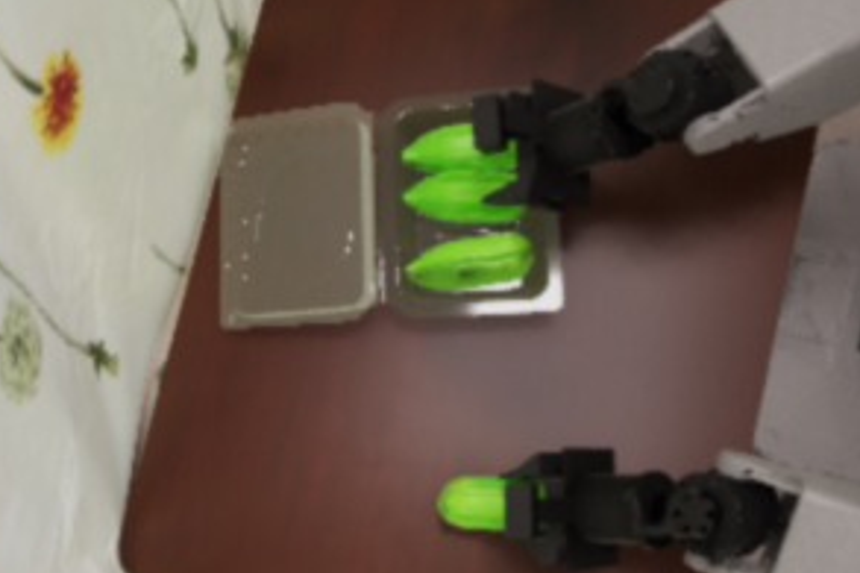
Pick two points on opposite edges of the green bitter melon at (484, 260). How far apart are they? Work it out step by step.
Actual span ≈ 12.8 cm
Opposite edges: (405, 272), (534, 254)
Span in pixels = sqrt((534 - 405)^2 + (272 - 254)^2) = 130 px
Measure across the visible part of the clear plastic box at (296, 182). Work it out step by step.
Actual span ≈ 22.4 cm
Opposite edges: (294, 108), (300, 322)
Span in pixels = sqrt((300 - 294)^2 + (322 - 108)^2) = 214 px
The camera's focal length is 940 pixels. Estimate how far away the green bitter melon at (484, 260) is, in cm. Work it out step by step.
Distance from the camera = focal length * actual span / span in pixels = 940 * 12.8 / 130 = 92.6 cm
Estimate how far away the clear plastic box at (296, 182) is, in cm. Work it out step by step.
Distance from the camera = focal length * actual span / span in pixels = 940 * 22.4 / 214 = 98.4 cm
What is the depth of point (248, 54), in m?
1.029
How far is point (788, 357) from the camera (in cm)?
138.8
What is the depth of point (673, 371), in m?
0.931
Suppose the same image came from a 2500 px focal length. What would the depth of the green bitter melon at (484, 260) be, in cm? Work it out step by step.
Distance from the camera = focal length * actual span / span in pixels = 2500 * 12.8 / 130 = 246.2 cm
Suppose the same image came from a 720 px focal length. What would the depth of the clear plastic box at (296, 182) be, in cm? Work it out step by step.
Distance from the camera = focal length * actual span / span in pixels = 720 * 22.4 / 214 = 75.4 cm
